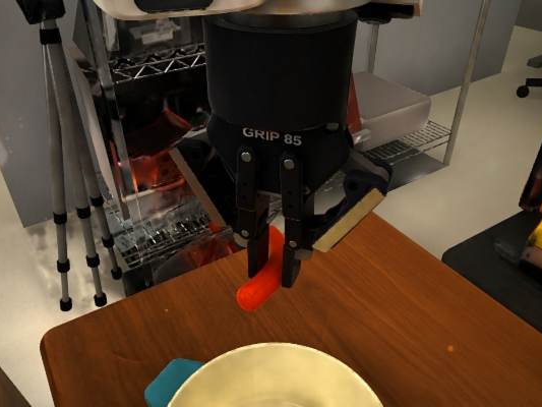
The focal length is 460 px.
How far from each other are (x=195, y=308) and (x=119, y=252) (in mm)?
1051

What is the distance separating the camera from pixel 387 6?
0.265 meters

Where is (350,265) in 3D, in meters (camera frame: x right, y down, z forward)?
(0.072, 0.055, 0.414)

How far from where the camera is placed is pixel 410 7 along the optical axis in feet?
0.862

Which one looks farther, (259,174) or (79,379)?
(79,379)

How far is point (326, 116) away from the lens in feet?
0.721

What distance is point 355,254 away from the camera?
16.75 inches

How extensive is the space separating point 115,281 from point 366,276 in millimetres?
1003

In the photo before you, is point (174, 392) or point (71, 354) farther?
point (71, 354)

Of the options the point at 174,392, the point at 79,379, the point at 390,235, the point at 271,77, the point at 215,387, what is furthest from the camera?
the point at 390,235

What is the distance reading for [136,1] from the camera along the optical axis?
0.541 ft

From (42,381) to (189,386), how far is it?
92.3 cm

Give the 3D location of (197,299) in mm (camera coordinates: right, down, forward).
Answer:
(-61, 80, 381)

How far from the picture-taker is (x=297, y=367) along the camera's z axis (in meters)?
0.283

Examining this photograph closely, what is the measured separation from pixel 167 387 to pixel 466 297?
0.254m

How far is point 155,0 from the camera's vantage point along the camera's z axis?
0.167 m

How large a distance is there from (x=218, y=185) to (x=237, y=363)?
0.368 feet

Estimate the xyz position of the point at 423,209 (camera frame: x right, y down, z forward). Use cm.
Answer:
(50.5, 1.8, 152.0)

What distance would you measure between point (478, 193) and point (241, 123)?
1557mm

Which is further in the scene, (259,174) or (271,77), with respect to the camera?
(259,174)

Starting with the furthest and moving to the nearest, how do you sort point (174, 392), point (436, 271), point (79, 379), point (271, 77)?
point (436, 271)
point (79, 379)
point (174, 392)
point (271, 77)

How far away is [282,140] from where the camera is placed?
246mm

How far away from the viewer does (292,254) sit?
28.9cm
